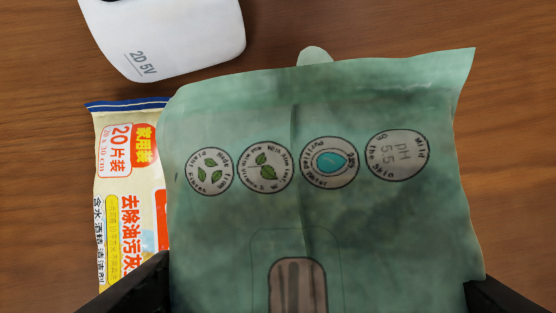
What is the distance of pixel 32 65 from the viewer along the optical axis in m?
0.249

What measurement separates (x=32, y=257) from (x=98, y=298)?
0.216 meters

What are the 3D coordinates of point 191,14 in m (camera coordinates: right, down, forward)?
(-0.052, -0.085, 0.198)

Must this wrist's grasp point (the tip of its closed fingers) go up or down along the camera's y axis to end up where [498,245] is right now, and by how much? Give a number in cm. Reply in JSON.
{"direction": "down", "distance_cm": 3.2}

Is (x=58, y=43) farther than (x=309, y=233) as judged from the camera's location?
Yes

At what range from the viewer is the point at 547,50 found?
25.9cm

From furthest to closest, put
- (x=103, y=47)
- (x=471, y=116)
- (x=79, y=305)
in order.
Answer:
(x=471, y=116) > (x=79, y=305) > (x=103, y=47)

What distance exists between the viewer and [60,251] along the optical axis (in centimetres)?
23.1

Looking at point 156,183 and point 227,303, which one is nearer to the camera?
point 227,303

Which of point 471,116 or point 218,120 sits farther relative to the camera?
point 471,116

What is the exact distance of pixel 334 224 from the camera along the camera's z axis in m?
0.077

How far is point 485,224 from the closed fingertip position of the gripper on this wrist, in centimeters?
20.6

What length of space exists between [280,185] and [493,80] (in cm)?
25.2

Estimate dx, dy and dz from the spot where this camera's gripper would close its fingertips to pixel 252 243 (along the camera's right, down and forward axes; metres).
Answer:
(-0.012, -0.011, -0.014)

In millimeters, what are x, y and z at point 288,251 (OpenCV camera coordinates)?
(2, 23, 78)

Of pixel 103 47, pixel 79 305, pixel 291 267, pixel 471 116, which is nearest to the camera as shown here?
pixel 291 267

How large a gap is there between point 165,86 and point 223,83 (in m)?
0.176

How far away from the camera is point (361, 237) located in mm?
77

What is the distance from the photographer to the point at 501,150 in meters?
0.248

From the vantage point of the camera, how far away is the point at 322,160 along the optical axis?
7.6cm

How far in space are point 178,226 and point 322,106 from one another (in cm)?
4.9

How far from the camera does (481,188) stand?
0.799 feet

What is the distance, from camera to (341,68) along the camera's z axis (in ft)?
0.268

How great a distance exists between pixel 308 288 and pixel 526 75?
0.904 feet

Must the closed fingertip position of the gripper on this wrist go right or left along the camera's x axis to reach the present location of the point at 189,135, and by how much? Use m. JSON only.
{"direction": "left", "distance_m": 0.030}

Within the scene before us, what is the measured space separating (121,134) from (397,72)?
174 millimetres

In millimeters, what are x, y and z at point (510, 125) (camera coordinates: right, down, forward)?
(176, -24, 251)
